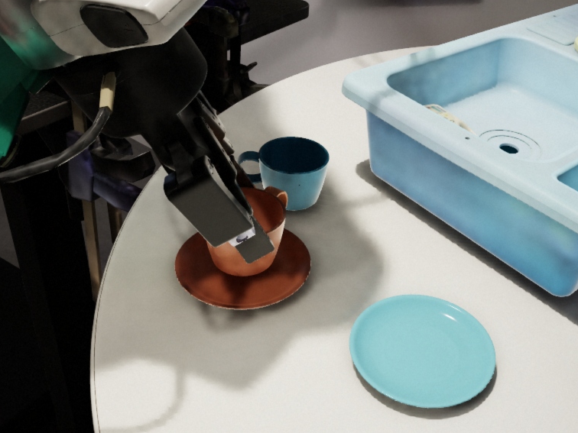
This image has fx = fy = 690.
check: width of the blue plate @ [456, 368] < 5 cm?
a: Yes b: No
b
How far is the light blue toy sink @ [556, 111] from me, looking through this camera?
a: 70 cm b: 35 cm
a
